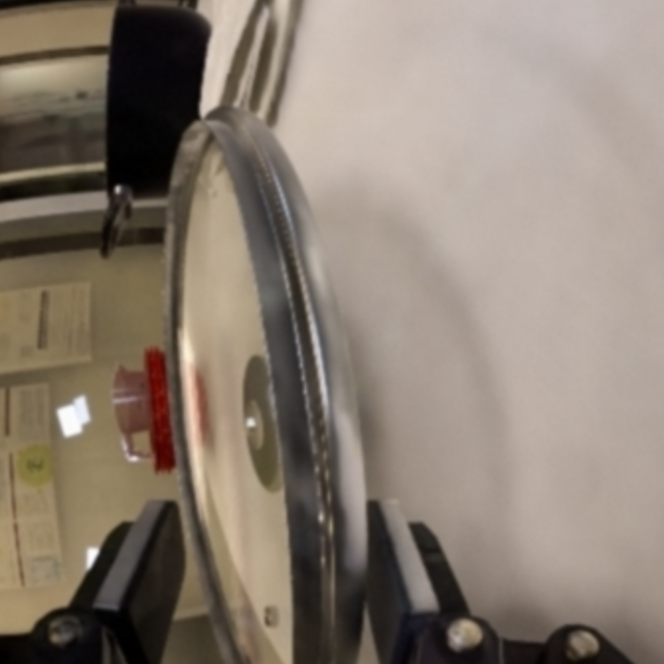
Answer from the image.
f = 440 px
camera depth of point (599, 334) = 7.8 centimetres
the glass pot lid at (267, 518) camera distance = 16.8 centimetres
point (374, 465) range from camera = 16.0 centimetres
point (323, 234) camera depth = 19.2 centimetres
point (585, 597)/point (451, 520) closer to camera = point (585, 597)
depth at point (174, 372) = 27.8 centimetres
point (451, 591) depth = 6.6 centimetres
